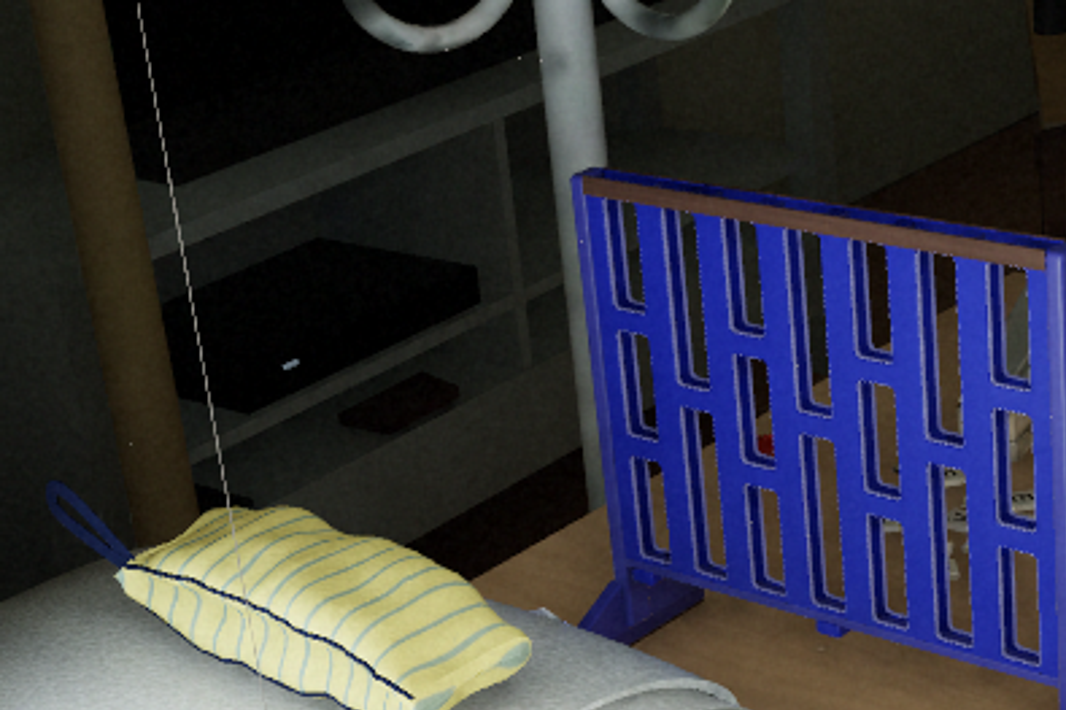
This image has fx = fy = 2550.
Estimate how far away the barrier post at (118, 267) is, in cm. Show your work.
Physical span ~ 6.2 cm
Opposite edges: (82, 275), (150, 261)
Apparent span = sqrt((150 - 82)**2 + (275 - 261)**2) = 69 px
Distance from the camera = focal length * physical span / apparent span = 2550 * 6.2 / 69 = 229.1 cm
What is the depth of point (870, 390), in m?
1.111
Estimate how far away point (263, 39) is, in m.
2.835
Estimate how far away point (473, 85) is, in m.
2.989
